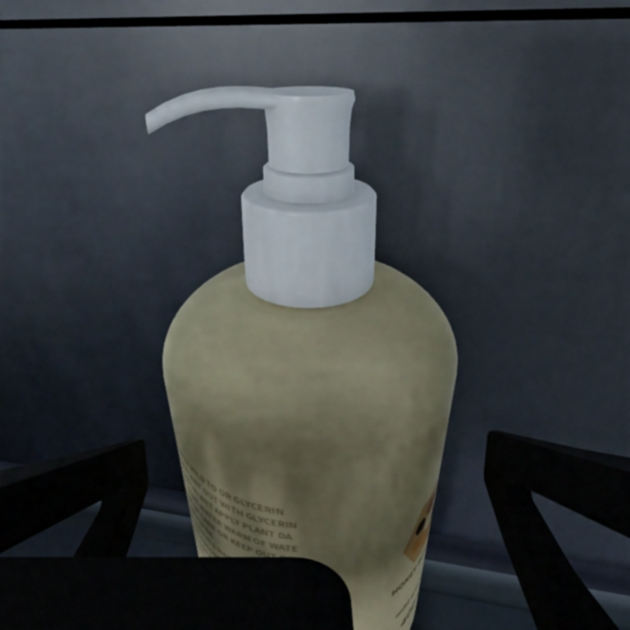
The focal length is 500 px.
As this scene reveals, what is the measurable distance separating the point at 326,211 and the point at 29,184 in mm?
121

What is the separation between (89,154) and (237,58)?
0.06m

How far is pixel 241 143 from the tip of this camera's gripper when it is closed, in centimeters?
9.0

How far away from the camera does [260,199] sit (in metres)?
0.10

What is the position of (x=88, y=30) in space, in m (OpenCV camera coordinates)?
(-0.062, -0.078, 0.136)

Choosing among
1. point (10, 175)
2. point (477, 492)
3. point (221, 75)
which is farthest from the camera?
point (477, 492)

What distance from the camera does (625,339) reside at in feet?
0.48

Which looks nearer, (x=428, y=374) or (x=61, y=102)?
(x=428, y=374)

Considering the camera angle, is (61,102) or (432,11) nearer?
(432,11)

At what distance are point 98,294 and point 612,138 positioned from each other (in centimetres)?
16.6

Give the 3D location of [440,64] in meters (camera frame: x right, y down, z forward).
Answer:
(0.031, -0.062, 0.123)

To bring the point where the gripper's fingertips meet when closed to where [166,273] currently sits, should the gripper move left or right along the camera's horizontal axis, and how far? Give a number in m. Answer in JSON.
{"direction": "left", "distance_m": 0.050}

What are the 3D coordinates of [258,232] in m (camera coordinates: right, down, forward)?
(-0.011, -0.016, 0.099)

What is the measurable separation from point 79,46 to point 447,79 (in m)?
0.10

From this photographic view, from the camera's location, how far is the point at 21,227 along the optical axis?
0.17 m

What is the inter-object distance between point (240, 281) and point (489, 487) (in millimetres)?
81

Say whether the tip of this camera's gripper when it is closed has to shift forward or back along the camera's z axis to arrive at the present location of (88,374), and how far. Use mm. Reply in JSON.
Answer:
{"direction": "forward", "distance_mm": 70}

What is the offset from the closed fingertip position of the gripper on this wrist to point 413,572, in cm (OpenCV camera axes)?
(2.7, 3.2, 0.4)

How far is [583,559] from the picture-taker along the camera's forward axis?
0.638 feet

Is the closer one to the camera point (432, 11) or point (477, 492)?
point (432, 11)

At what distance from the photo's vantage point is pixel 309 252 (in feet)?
0.32

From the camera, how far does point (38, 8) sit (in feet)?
0.45

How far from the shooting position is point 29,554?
19.6cm

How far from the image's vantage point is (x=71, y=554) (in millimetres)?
195

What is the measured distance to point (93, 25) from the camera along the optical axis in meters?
0.14

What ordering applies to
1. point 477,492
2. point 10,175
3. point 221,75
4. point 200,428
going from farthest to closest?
point 477,492 → point 10,175 → point 221,75 → point 200,428

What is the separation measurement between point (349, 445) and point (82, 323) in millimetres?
135
